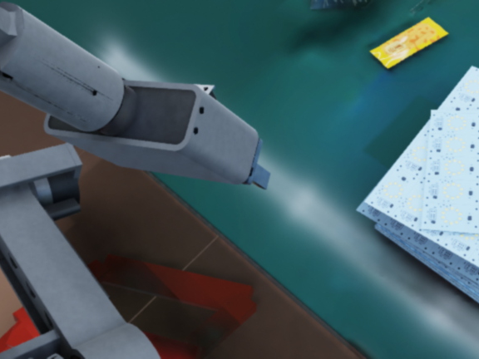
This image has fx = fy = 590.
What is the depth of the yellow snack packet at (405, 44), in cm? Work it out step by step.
True size ≈ 11.2 cm
Opposite edges: (379, 59), (439, 25)
Size in pixels = sqrt((439 - 379)^2 + (59 - 25)^2) = 69 px
Distance = focal length * true size / size in pixels = 590 * 11.2 / 69 = 95.8 cm
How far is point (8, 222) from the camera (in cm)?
51.9
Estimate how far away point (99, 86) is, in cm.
36.7
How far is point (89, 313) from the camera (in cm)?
45.9
